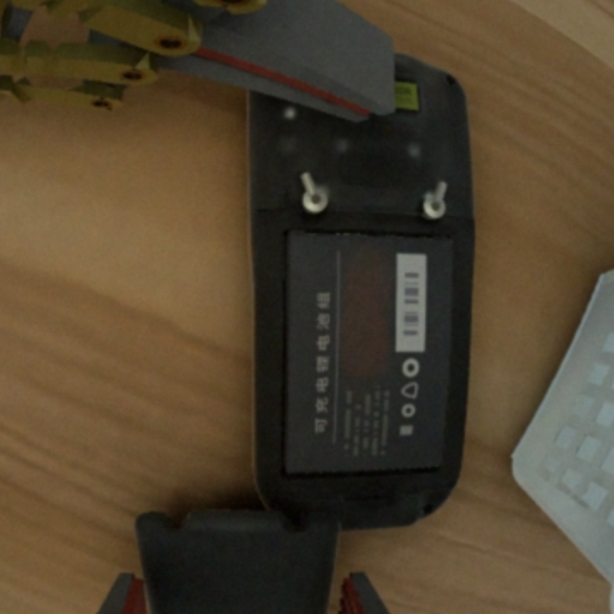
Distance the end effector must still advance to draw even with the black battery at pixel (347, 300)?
roughly 1.1 cm

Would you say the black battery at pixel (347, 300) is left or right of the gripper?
right

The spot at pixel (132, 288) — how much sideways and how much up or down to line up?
3.6 cm left / 9.7 cm up

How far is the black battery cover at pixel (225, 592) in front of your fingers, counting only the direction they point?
roughly 0.8 cm

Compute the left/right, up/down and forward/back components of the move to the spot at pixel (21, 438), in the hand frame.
8.0 cm left / 4.5 cm up / 2.9 cm forward

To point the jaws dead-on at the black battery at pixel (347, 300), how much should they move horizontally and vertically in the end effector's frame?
3.1 cm right / 9.3 cm up

